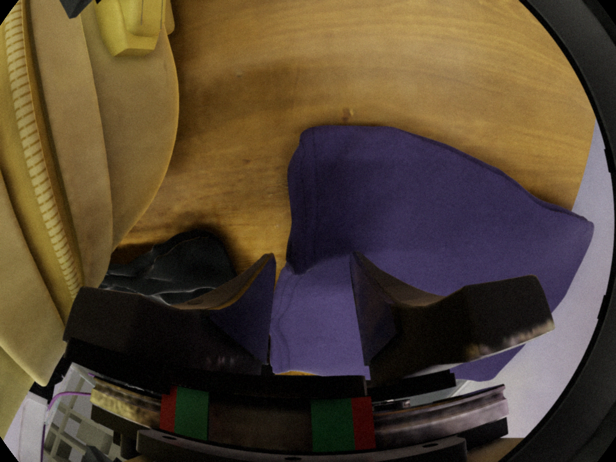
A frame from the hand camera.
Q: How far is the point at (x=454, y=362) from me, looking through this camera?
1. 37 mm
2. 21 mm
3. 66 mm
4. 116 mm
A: 1
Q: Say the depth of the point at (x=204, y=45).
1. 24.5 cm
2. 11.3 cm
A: 2
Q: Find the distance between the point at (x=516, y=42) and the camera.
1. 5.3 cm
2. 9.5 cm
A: 2
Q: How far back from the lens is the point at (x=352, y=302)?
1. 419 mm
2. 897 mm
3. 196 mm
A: 3
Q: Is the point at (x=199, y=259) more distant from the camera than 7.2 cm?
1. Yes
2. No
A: 1
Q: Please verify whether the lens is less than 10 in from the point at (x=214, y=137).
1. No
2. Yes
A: 2
